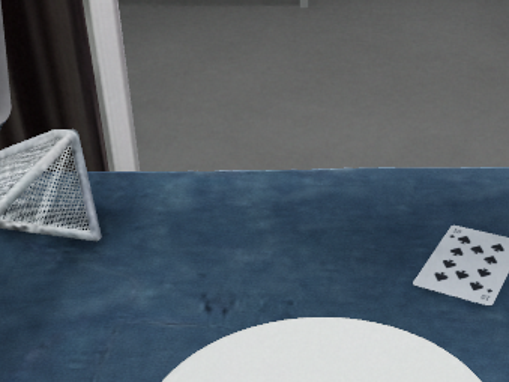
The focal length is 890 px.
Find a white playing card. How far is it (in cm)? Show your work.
Pixel: (448, 268)
Endpoints: (432, 253), (507, 274)
Apparent size = sqrt((507 - 432)**2 + (274 - 253)**2) = 78 px
True size ~ 5.5 cm
Distance from the camera = focal length * true size / apparent size = 890 * 5.5 / 78 = 62.8 cm
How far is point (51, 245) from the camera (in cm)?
63.9
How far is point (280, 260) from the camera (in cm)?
63.0
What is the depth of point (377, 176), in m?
0.73
